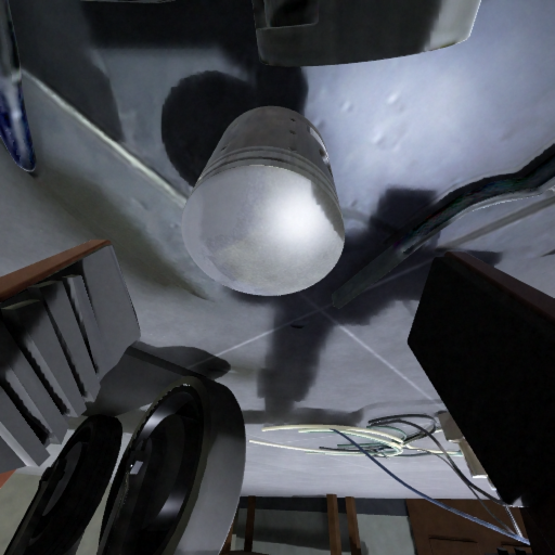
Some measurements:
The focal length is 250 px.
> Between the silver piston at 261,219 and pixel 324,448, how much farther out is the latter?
22.3 in.
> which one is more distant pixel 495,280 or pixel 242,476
Pixel 242,476.
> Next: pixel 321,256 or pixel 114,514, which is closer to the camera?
Pixel 321,256.
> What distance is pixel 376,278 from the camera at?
6.6 in.
